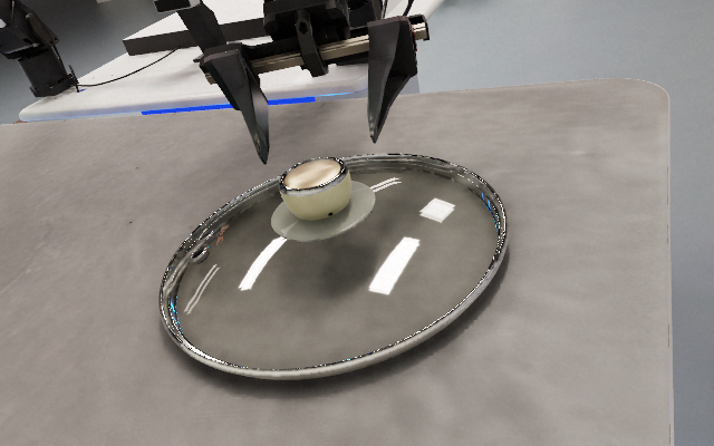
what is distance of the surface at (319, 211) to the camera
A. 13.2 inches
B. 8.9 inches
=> A
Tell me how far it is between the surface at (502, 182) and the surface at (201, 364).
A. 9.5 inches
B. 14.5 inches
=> A
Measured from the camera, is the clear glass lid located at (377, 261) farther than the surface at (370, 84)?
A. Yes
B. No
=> B
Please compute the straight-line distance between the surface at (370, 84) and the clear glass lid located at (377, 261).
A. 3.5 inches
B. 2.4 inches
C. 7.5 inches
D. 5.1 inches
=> D
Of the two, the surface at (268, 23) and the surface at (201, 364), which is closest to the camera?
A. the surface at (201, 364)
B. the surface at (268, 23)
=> A
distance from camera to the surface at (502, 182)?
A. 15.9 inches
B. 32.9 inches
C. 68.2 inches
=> A
